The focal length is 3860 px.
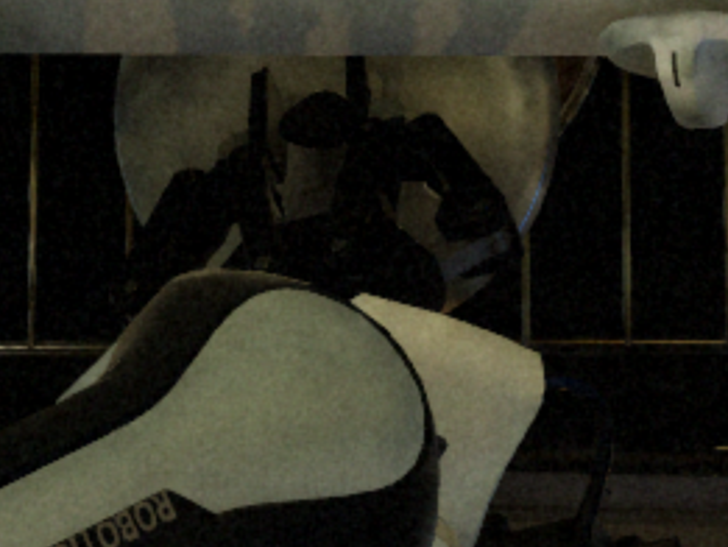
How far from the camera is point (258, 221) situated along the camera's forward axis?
4.139 ft

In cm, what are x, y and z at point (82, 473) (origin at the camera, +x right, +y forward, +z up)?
(-7.0, 96.3, -4.9)

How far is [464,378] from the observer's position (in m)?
1.135

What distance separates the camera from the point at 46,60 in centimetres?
177.0

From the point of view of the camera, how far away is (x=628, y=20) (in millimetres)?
1147

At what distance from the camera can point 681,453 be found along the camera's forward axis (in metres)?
1.535

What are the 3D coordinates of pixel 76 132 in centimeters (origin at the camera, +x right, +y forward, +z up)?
(-12.7, 171.2, 6.2)

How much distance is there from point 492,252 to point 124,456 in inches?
11.75

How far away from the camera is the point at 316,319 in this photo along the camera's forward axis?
1026mm

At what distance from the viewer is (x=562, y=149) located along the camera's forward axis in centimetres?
165.8

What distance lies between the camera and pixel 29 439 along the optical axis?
96.1 cm

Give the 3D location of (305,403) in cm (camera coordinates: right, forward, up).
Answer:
(-1.5, 100.5, -3.4)

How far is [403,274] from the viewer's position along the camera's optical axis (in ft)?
4.057

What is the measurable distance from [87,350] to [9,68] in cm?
33.1

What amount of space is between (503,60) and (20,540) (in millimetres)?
438

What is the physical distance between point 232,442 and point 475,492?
182mm

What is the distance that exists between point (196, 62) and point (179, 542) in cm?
41.5
